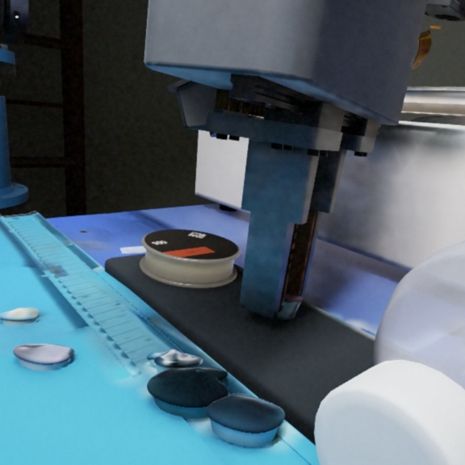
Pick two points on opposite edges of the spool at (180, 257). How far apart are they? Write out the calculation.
Real size: about 4.3 cm
Opposite edges: (145, 254), (233, 263)
Size in the image = sqrt((233 - 145)^2 + (263 - 254)^2) = 88 px
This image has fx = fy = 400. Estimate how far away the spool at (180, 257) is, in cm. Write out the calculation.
Distance from the camera = focal length * real size / size in the image = 400 * 4.3 / 88 = 19.5 cm
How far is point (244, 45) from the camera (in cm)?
8.4
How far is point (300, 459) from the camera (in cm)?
10.3
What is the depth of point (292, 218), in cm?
13.9
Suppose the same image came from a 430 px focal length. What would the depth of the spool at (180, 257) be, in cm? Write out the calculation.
Distance from the camera = focal length * real size / size in the image = 430 * 4.3 / 88 = 21.0 cm
